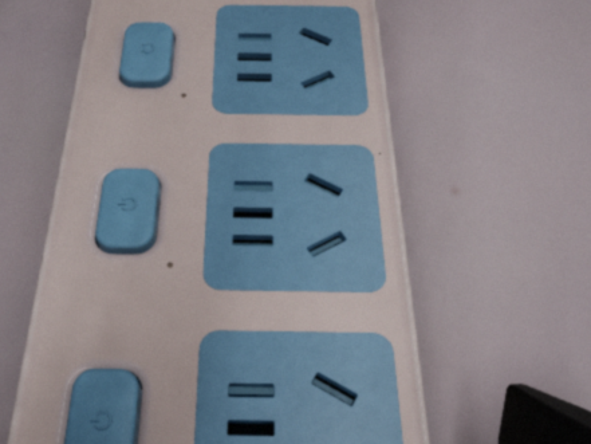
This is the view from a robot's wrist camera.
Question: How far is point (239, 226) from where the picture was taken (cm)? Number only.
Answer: 13.0

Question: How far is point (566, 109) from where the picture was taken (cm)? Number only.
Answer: 19.0

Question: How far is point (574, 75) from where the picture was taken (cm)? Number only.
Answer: 19.7

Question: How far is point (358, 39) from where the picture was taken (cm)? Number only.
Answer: 15.8

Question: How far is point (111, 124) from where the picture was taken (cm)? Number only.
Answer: 14.1

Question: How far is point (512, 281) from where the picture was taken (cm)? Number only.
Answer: 16.2

